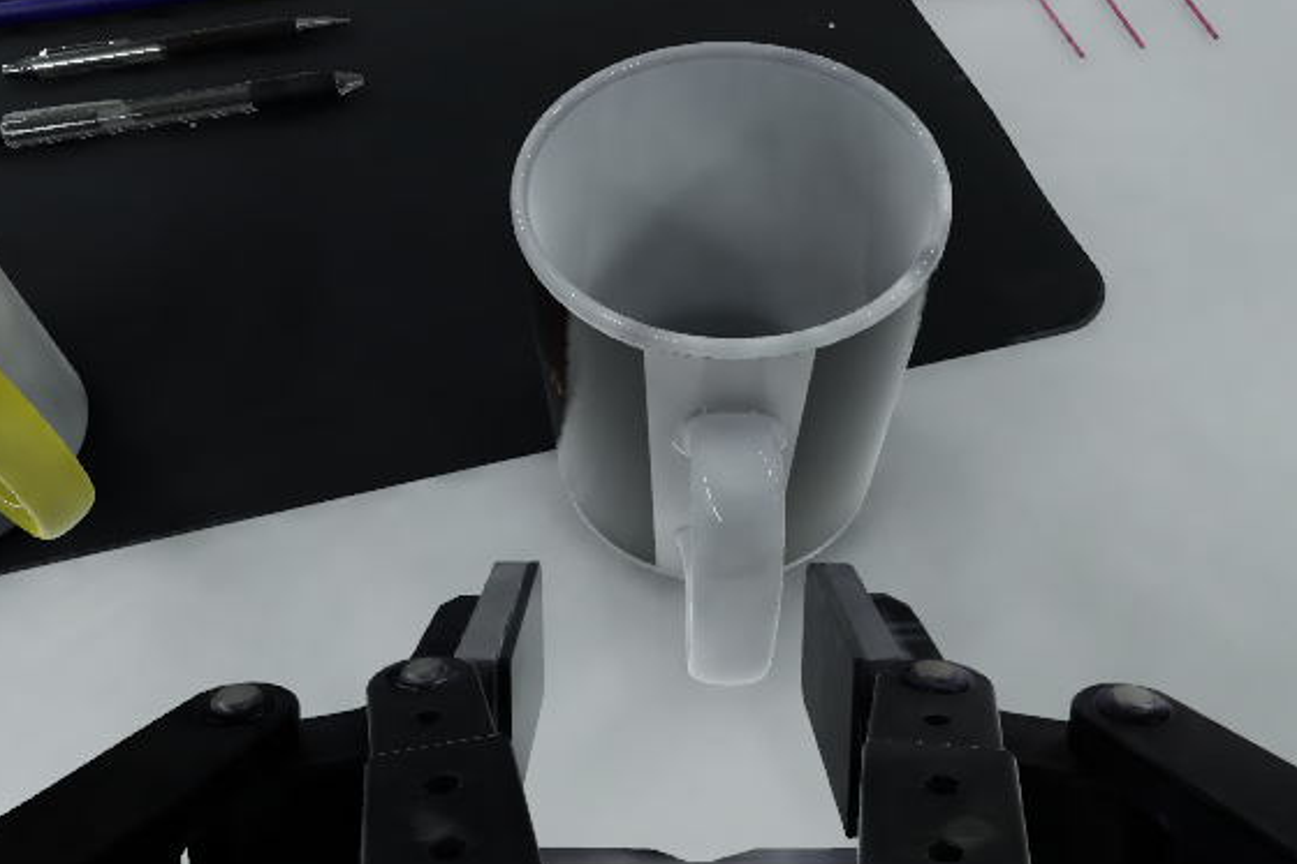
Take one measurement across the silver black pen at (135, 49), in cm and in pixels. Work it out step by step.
Actual size ≈ 13.0 cm
Endpoints: (2, 70), (346, 18)
Size in pixels = √((346 − 2)² + (70 − 18)²) = 348 px
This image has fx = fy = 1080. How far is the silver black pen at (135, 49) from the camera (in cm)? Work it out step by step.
Depth = focal length × actual size / size in pixels = 1080 × 13.0 / 348 = 40.3 cm
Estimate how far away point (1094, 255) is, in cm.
34.1
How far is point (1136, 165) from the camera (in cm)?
36.6
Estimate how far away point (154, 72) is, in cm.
41.5
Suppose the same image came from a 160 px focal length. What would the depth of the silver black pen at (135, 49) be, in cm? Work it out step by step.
Depth = focal length × actual size / size in pixels = 160 × 13.0 / 348 = 6.0 cm
